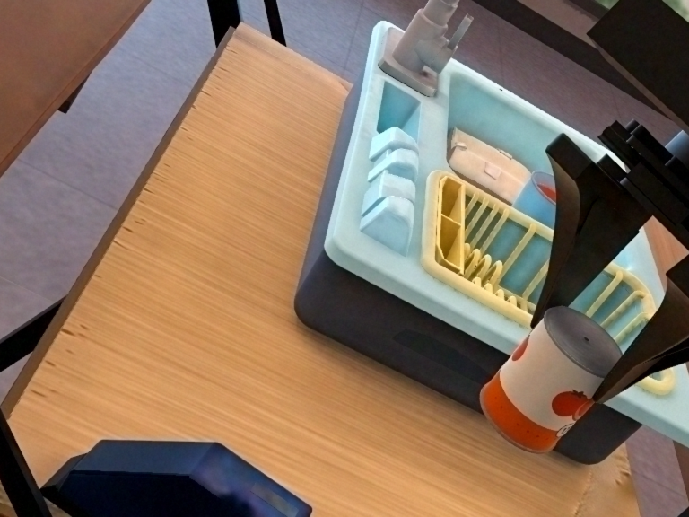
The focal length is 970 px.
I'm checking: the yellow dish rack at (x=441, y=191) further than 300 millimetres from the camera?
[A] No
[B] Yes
B
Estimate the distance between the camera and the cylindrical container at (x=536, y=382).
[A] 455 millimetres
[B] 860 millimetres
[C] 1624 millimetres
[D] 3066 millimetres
A
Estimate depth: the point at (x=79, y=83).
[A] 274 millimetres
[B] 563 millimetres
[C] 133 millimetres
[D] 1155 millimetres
B
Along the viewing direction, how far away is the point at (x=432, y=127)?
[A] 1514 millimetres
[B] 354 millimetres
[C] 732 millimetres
C
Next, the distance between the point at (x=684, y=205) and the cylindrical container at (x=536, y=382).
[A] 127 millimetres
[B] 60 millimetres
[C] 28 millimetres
A
